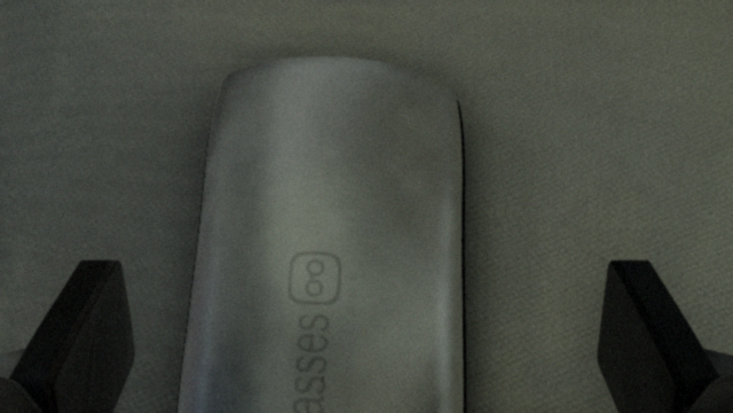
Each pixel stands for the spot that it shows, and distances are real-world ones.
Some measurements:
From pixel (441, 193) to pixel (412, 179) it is 0.007 metres.
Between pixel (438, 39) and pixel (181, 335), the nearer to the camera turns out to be pixel (181, 335).
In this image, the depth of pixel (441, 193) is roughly 0.195 metres.
